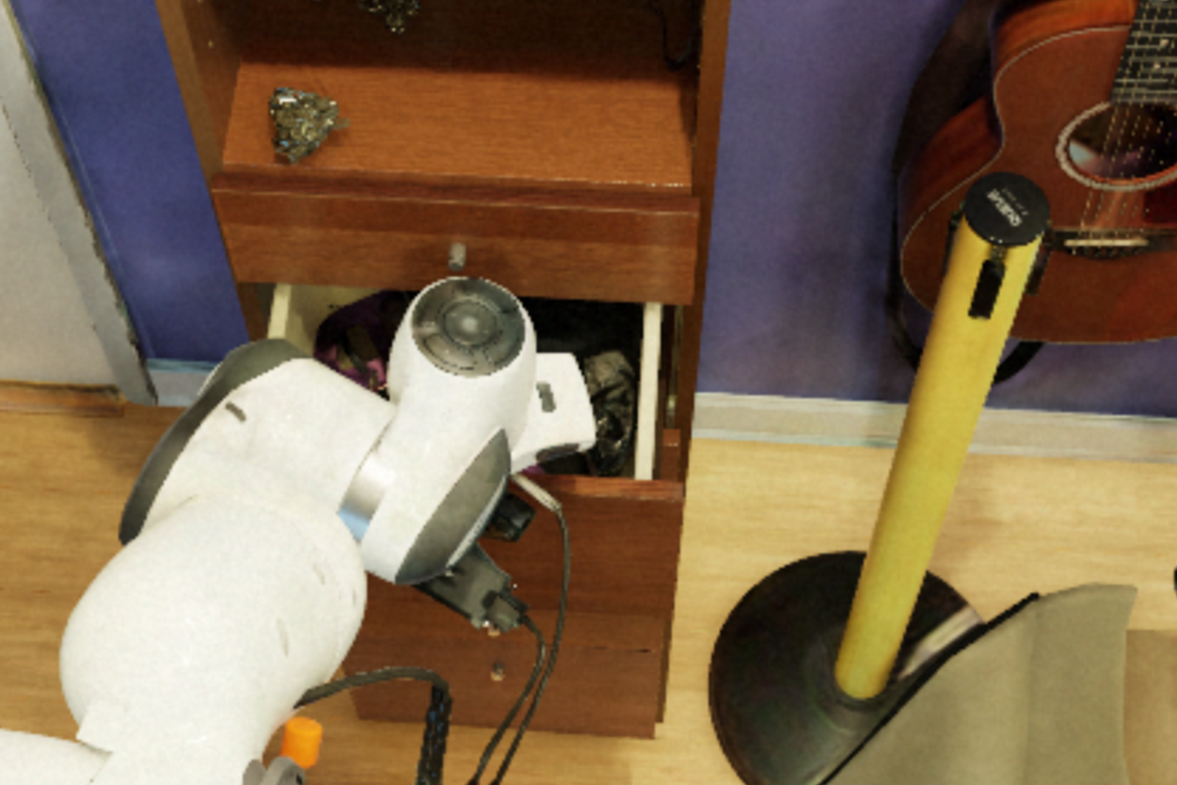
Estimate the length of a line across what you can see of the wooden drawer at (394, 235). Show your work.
True size ≈ 34.9 cm
Endpoints: (220, 226), (696, 251)
Size in pixels = √((696 - 220)² + (251 - 226)²) = 477 px
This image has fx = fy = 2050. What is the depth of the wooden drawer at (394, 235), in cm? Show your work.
Distance = focal length × true size / size in pixels = 2050 × 34.9 / 477 = 150.0 cm
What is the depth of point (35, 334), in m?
2.508
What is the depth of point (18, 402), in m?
2.602
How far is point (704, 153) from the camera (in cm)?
141.0
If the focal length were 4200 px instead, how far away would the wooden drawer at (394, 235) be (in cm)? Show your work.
Distance = focal length × true size / size in pixels = 4200 × 34.9 / 477 = 307.3 cm
